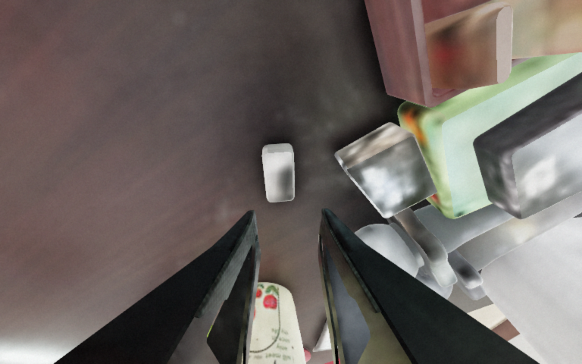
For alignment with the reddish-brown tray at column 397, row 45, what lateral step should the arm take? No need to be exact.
About 2 in to the right, I think.
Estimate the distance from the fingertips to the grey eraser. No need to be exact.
About 2 in.
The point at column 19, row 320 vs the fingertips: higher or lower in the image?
The point at column 19, row 320 is lower in the image.
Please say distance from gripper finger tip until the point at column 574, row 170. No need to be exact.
Roughly 6 in.
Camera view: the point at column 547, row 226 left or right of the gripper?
Right.
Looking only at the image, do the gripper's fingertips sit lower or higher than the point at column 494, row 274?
In the image, the gripper's fingertips appear higher than the point at column 494, row 274.
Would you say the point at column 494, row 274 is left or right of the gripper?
Right, as far as I can tell.
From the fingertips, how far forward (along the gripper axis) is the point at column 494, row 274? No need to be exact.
2 in ahead.
